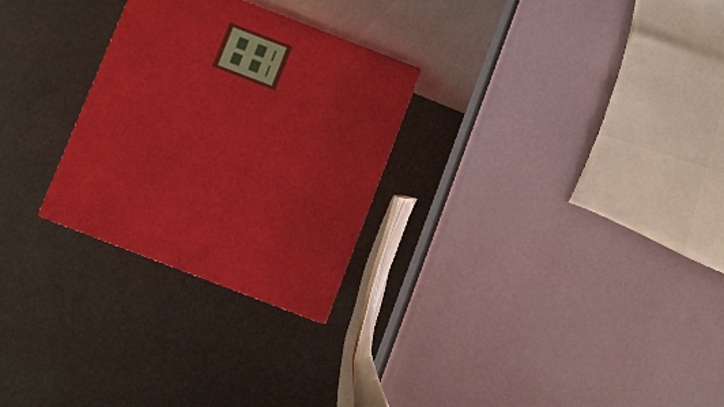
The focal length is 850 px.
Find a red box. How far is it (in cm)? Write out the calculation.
Location: (229, 94)
Edge pixels: (90, 88), (372, 197)
Apparent size = sqrt((372 - 90)^2 + (197 - 88)^2) = 302 px
Real size: about 30.9 cm
Depth = focal length * real size / apparent size = 850 * 30.9 / 302 = 87.0 cm
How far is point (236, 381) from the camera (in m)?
1.026
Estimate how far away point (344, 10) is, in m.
0.782
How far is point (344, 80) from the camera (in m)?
0.878
